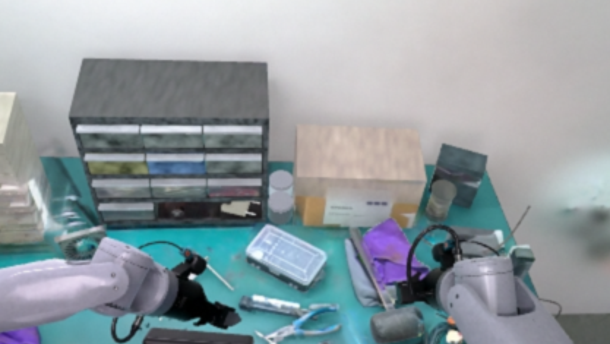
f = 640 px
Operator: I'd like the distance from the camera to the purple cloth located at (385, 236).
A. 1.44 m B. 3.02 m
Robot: A
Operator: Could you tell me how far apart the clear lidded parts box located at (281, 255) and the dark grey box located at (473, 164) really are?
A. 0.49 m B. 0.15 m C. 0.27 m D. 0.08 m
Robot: A
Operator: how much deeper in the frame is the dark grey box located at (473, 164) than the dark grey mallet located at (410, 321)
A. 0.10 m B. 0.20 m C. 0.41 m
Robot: B
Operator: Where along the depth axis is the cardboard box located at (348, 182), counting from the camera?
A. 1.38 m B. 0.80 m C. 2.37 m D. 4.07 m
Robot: A
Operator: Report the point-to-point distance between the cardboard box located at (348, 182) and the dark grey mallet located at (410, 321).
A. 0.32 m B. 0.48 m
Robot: A
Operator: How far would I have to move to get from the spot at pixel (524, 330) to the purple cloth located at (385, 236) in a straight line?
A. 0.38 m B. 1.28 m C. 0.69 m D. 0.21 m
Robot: C
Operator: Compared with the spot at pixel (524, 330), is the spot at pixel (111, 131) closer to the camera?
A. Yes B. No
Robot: B
